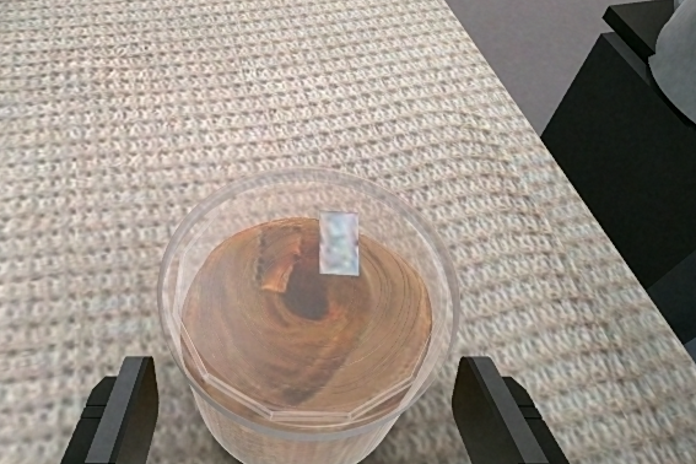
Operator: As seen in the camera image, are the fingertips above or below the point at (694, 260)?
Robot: Below
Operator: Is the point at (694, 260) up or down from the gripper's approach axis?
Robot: Down
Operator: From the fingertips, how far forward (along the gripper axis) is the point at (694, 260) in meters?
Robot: Approx. 0.149 m
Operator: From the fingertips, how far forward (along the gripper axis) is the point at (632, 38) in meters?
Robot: Approx. 0.226 m
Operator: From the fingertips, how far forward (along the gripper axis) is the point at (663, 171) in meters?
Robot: Approx. 0.172 m
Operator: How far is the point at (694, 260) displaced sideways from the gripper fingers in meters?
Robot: Right: 0.238 m
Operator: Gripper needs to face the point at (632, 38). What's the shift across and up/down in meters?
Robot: Right: 0.213 m, up: 0.064 m
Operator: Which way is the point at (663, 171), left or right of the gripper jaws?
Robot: Right
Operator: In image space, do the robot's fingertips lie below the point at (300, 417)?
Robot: No
